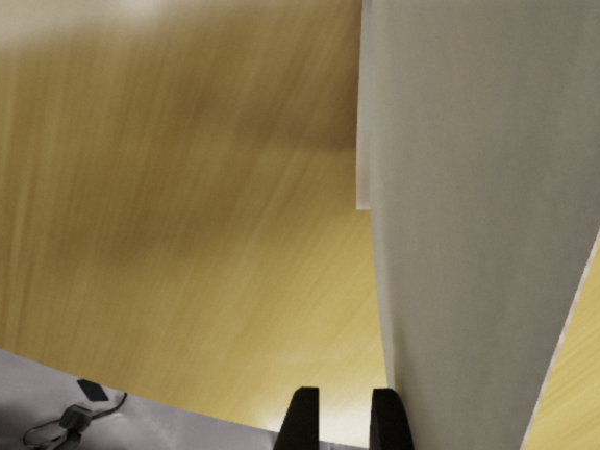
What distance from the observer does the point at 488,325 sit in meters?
0.042

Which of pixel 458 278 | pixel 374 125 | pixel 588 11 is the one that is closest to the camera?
pixel 588 11

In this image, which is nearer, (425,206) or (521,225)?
(521,225)

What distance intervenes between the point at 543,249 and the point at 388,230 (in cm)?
7.6

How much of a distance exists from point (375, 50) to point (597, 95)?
9.2cm

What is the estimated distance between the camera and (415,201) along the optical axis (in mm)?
75

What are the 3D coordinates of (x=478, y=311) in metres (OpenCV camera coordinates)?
(0.011, 0.005, 0.044)

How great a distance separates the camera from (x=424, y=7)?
2.46 inches

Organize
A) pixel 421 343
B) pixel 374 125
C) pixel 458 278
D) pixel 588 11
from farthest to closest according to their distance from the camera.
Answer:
pixel 374 125
pixel 421 343
pixel 458 278
pixel 588 11

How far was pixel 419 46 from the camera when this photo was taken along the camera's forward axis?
0.066m

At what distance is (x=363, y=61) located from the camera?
12.7 centimetres

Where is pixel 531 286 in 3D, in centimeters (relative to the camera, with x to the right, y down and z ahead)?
(1.1, 0.3, 3.3)

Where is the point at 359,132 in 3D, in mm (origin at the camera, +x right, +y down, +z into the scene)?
(11, -17, 139)

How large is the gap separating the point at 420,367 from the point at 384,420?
0.069 ft

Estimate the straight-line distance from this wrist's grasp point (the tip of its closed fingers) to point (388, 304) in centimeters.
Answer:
1.8

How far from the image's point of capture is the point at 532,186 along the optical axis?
31 millimetres

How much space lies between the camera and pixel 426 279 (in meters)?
0.069

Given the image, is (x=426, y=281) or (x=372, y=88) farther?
(x=372, y=88)

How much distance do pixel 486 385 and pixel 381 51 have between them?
6.9cm

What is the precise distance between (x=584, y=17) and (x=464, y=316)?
0.092 feet

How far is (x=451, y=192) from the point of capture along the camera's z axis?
2.07 inches

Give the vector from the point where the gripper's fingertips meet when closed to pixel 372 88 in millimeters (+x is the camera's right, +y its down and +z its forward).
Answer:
(6, -51, 14)

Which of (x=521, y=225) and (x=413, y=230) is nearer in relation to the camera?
(x=521, y=225)

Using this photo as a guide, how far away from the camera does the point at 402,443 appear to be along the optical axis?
92mm

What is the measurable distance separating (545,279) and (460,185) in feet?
0.059
